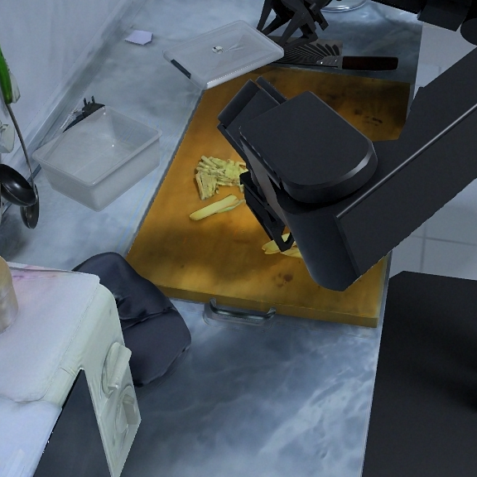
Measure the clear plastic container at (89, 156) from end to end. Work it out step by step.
Real span ~ 17.7 cm
Edges: (54, 189), (151, 125)
Span in pixels = sqrt((151 - 54)**2 + (189 - 125)**2) = 116 px
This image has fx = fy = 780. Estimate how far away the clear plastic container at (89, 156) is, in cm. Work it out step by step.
Depth = focal length * real span / span in pixels = 780 * 17.7 / 116 = 119.0 cm
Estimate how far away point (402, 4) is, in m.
1.41
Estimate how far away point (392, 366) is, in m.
1.62
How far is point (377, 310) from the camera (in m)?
1.01
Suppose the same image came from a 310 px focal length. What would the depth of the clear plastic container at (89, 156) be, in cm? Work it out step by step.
Depth = focal length * real span / span in pixels = 310 * 17.7 / 116 = 47.3 cm
